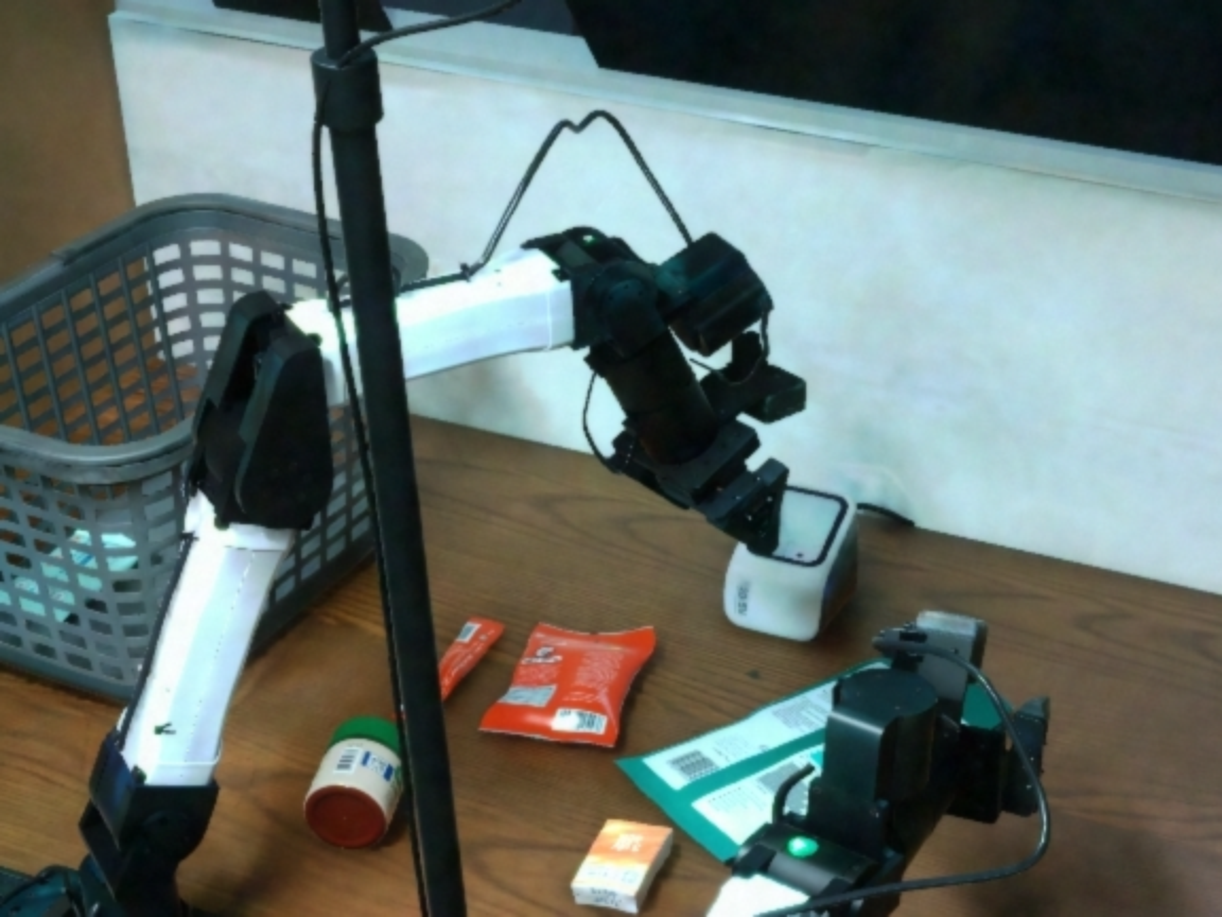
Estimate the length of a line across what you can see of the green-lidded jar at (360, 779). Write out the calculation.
Real size ≈ 8.3 cm
Edges: (333, 844), (377, 741)
Size in pixels = sqrt((377 - 333)^2 + (844 - 741)^2) = 112 px
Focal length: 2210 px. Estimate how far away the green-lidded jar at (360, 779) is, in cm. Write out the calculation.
Depth = focal length * real size / size in pixels = 2210 * 8.3 / 112 = 163.8 cm
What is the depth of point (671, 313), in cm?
153.6
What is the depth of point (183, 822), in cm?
147.4
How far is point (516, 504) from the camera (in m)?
2.11
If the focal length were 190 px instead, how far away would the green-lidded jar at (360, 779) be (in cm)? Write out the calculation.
Depth = focal length * real size / size in pixels = 190 * 8.3 / 112 = 14.1 cm
